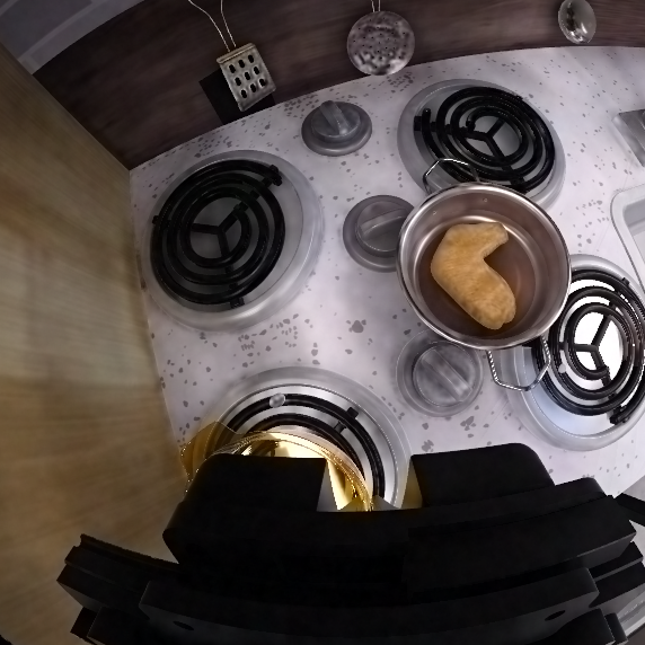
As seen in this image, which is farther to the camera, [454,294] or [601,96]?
[601,96]

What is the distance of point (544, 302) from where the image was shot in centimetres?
17.9

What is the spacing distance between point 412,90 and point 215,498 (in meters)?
0.299

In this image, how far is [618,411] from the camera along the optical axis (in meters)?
0.165

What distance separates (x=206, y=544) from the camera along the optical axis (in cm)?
3.7

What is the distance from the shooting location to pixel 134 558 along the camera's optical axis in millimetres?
38

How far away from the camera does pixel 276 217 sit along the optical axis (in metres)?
0.211

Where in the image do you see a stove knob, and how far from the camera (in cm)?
[449,381], 17.9 cm

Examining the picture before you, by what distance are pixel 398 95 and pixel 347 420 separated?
244mm

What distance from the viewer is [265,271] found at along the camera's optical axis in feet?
0.678

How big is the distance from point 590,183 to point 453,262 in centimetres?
15.4

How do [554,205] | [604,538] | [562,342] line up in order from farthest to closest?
[554,205]
[562,342]
[604,538]

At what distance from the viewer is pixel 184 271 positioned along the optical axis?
0.704 feet

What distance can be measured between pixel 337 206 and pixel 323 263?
4.1cm

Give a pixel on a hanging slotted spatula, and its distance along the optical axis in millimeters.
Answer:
(258, 63), 189 millimeters

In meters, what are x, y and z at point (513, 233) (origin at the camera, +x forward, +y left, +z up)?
(0.197, -0.122, 0.055)

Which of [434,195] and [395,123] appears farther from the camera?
[395,123]

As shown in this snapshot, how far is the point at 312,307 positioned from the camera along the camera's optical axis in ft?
0.716

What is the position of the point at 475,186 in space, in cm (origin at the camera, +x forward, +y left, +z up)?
(18.2, -8.9, 7.9)
